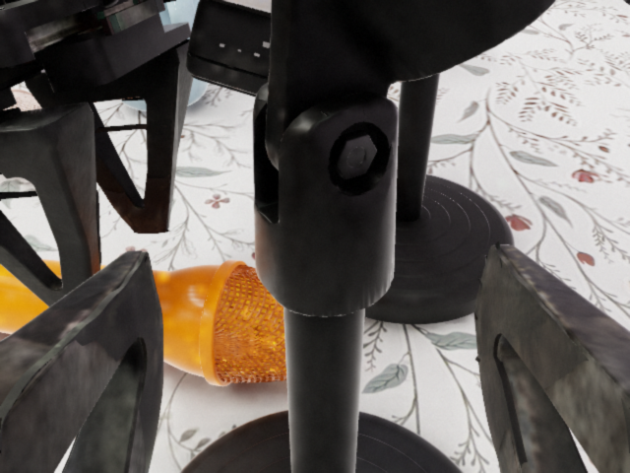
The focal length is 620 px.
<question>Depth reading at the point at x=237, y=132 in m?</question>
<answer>Approximately 0.431 m.</answer>
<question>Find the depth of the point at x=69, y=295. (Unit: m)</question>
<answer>0.080 m, roughly.</answer>
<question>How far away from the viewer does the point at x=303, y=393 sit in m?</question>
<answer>Around 0.129 m.</answer>
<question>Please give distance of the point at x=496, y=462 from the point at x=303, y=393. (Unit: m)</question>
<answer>It's about 0.132 m.</answer>
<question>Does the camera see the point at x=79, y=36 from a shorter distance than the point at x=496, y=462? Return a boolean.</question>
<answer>true</answer>
